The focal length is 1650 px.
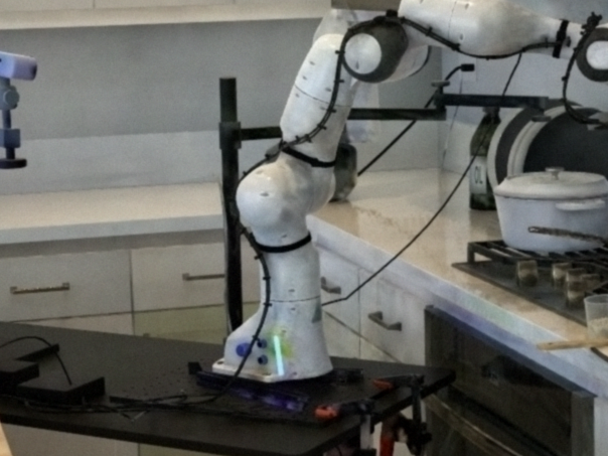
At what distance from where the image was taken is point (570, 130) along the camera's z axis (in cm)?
374.4

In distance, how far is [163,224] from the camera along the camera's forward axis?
4.21 metres

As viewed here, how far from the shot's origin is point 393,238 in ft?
12.44

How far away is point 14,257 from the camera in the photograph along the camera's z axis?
4.16 metres

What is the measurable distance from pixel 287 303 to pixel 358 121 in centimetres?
145.0

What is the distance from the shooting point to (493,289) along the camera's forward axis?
124.49 inches

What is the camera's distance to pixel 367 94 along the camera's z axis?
170.85 inches

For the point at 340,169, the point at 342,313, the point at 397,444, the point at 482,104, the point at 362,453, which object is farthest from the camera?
the point at 340,169

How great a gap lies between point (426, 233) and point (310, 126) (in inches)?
40.41

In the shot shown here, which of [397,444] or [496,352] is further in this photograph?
[397,444]

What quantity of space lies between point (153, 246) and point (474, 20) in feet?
5.66

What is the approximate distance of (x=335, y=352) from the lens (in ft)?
13.61

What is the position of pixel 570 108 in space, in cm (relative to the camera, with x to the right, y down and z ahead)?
(42.4, -19.1, 262.2)

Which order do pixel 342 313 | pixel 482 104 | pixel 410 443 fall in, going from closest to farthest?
pixel 410 443
pixel 482 104
pixel 342 313

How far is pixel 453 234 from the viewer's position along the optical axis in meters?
3.83

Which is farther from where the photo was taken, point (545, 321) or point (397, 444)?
point (397, 444)

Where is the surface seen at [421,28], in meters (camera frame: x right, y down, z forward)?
(0.195, -0.331, 2.732)

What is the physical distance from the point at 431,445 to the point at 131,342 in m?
0.67

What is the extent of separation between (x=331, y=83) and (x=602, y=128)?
1.565 feet

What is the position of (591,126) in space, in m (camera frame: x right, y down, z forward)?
(0.469, -0.166, 2.686)

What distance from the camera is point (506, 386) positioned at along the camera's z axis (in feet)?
9.88

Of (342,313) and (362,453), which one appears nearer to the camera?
(362,453)

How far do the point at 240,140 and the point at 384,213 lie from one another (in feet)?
2.69
